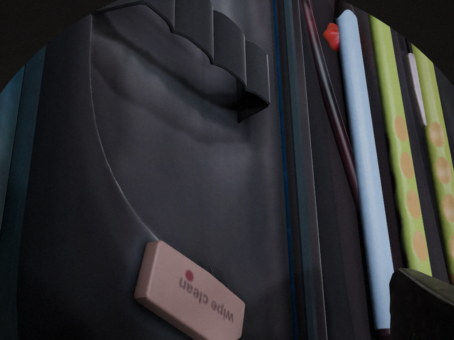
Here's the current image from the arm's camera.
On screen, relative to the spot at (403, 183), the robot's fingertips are lower.
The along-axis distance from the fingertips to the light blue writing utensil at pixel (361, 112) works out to 0.072 meters.
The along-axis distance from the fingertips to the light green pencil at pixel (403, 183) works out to 0.060 meters.
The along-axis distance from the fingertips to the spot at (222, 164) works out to 0.047 meters.
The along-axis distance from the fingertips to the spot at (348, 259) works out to 0.040 meters.
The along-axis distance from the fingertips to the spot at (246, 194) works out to 0.044 meters.
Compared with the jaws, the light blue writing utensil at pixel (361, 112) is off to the right.
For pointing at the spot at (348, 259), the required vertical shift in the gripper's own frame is down.
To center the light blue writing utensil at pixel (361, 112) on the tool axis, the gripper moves 0.046 meters right and 0.021 meters up.
